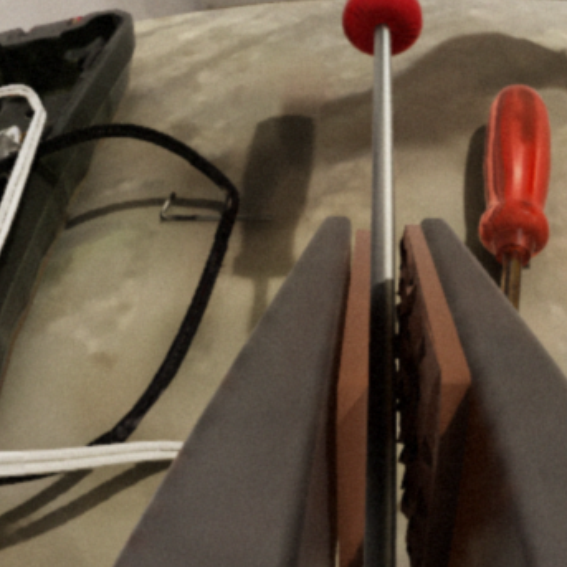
Input: In this picture, how far from the camera is the spot at pixel (258, 61)?
Output: 319 mm or so.
Input: If I'm looking through this camera, how far away is the black cord seen at (219, 247)?
Output: The camera is 220 mm from the black cord seen at (219, 247).
Input: the camera and the red screwdriver seen at (395, 15) less than 70 mm apart? Return a boolean.
Output: false
Input: So how far away from us is the spot at pixel (528, 228) in this picture?
Output: I'd estimate 184 mm.
Input: Of the spot at pixel (250, 293) and the spot at pixel (344, 248), which sits deeper in the scene?
Output: The more distant is the spot at pixel (250, 293).
Input: Measure how far the red screwdriver seen at (395, 15) and the black cord seen at (219, 247) are from each other.
Output: Best guess: 112 mm.
Input: The spot at pixel (476, 417): more than 58 mm from the lens or not? Return a boolean.
Output: false
Input: What is the distance between the spot at pixel (440, 15) and the spot at pixel (528, 228), measured point to point?
Output: I get 217 mm.
